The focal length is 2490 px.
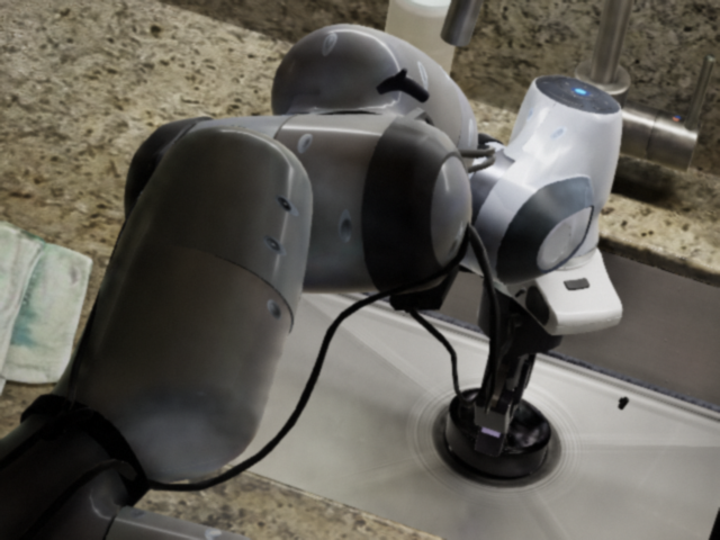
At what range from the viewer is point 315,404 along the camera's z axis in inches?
85.50

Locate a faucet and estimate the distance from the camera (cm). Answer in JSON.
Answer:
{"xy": [599, 72], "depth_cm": 211.8}

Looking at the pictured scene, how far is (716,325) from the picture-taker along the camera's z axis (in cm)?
216.4

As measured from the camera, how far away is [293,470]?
2.110m

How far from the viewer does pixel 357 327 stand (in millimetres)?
2249

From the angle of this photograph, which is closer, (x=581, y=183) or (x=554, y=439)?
(x=581, y=183)

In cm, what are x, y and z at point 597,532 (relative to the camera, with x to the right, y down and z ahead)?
(20.1, 22.2, 210.7)

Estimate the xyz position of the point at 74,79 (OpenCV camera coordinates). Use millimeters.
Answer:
(-253, -169, 2205)

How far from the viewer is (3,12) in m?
2.263

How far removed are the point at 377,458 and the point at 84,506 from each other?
856 millimetres

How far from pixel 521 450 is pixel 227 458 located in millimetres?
783

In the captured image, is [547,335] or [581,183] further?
[547,335]

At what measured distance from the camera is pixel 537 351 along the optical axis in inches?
79.72

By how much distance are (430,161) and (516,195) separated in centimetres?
38.5

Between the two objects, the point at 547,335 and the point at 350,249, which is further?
the point at 547,335

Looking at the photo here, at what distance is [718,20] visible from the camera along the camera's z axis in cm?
212.0

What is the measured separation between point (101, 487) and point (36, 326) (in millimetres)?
661

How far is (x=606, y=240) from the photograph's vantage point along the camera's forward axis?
7.041 ft
